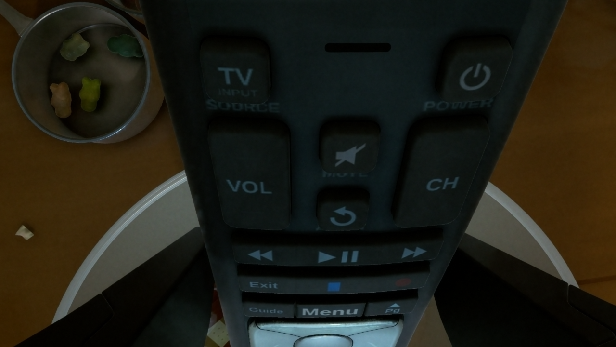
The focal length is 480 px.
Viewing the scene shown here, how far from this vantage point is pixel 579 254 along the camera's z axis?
22.8 centimetres

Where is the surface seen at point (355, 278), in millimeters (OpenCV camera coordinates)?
(8, 19, 84)

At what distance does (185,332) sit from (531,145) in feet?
0.659

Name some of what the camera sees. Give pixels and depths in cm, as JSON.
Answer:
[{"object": "green jelly sweet", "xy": [133, 45], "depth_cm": 22.9}, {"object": "pale orange jelly sweet", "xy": [60, 105], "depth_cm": 22.9}, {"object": "yellow-green jelly sweet", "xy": [91, 86], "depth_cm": 23.1}]

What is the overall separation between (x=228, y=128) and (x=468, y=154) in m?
0.031

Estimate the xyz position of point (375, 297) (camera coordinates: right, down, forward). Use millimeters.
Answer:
(13, 24, 92)

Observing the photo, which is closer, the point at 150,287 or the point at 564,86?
the point at 150,287

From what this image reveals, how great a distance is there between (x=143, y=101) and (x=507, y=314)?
0.589ft

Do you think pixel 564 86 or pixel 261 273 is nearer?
pixel 261 273

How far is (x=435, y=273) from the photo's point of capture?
90 millimetres

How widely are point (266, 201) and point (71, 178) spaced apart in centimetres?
20.7

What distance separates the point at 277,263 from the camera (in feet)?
0.263

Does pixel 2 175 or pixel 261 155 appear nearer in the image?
pixel 261 155

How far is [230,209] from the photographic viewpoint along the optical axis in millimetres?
69

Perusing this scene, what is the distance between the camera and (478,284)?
3.36 inches

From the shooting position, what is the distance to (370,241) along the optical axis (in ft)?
0.251

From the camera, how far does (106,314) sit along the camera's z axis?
6.6 centimetres

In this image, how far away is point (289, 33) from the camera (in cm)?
5.1
